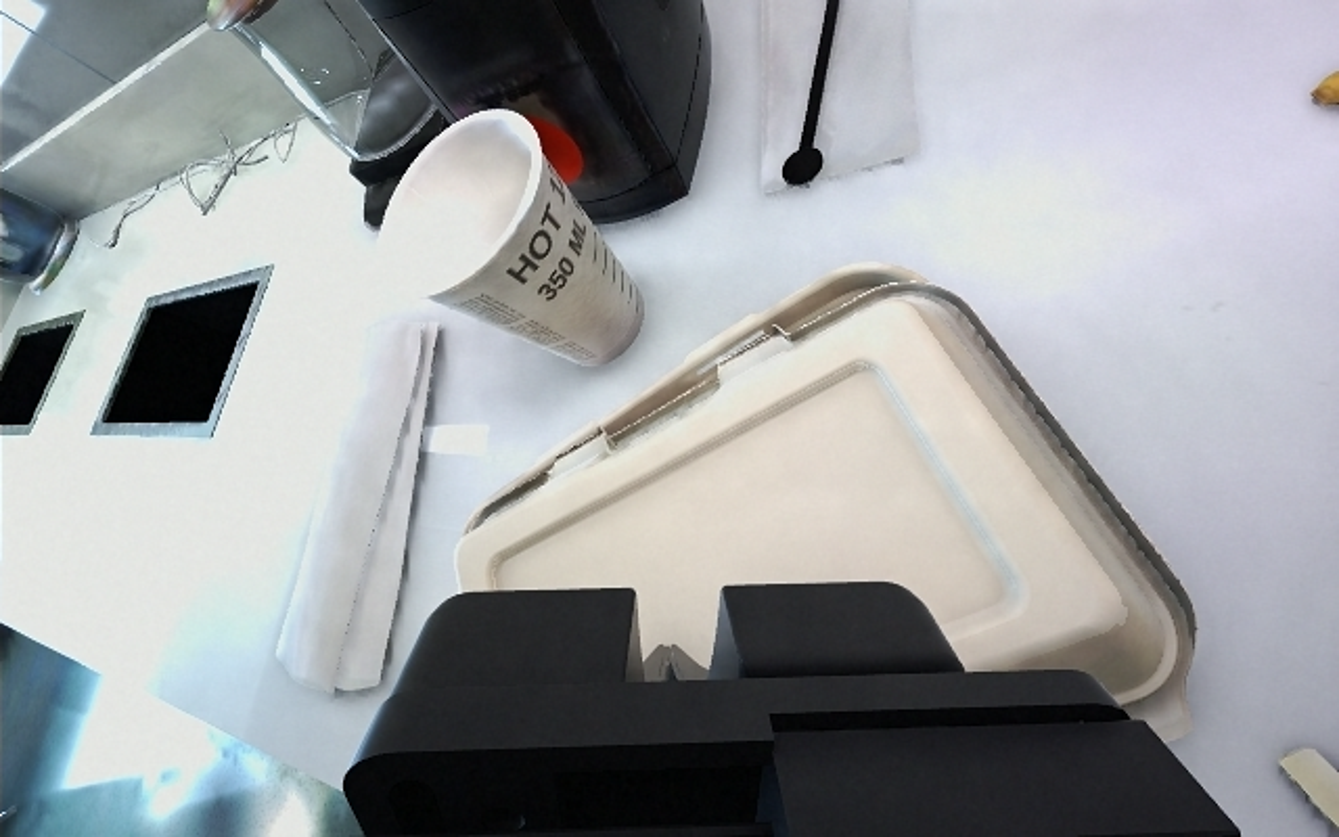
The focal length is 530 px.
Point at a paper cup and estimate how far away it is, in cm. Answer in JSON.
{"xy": [490, 189], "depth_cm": 26.4}
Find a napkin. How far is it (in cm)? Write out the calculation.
Location: (867, 40)
Opposite edges: (824, 91), (914, 91)
Size in the image = 914 − 824 = 90 px
Actual size ≈ 4.7 cm
Distance from the camera = focal length × actual size ÷ size in the image = 530 × 4.7 ÷ 90 = 27.7 cm
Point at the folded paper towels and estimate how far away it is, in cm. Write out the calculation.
Location: (369, 572)
Opposite edges: (323, 690), (399, 320)
Size in the image = √((399 − 323)² + (690 − 320)²) = 378 px
Actual size ≈ 23.9 cm
Distance from the camera = focal length × actual size ÷ size in the image = 530 × 23.9 ÷ 378 = 33.5 cm
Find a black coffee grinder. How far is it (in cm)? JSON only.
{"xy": [657, 88], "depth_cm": 27.0}
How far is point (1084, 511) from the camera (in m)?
0.145
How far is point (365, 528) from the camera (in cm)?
33.6
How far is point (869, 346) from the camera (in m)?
0.163
